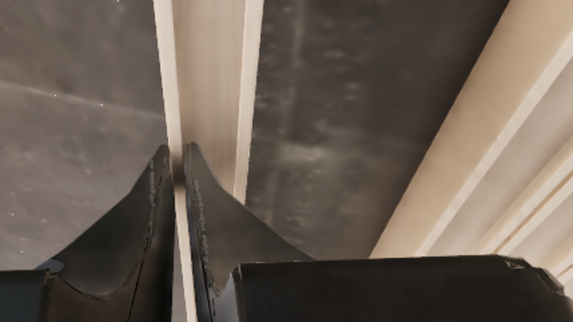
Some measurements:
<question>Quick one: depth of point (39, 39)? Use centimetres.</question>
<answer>19.9 cm</answer>
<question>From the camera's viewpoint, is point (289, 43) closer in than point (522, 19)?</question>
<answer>no</answer>
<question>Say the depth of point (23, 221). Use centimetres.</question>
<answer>34.7 cm</answer>
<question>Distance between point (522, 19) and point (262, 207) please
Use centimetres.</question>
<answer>15.3 cm</answer>
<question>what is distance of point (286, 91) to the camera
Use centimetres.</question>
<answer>20.0 cm</answer>
